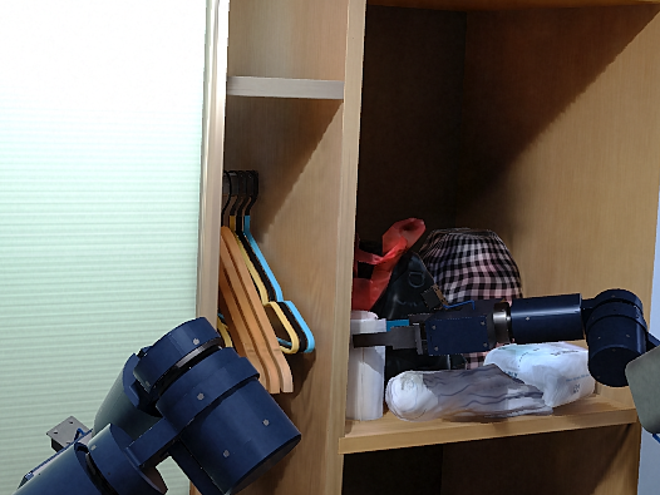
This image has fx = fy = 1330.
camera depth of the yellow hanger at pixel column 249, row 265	1.68 m
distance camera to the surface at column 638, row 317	1.55 m
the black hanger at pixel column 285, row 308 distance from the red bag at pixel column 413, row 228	0.33 m
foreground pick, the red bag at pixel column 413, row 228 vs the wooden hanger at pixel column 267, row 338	the wooden hanger
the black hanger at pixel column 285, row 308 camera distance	1.62 m
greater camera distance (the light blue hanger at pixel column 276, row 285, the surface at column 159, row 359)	the light blue hanger at pixel column 276, row 285
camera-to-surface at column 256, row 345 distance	1.58 m
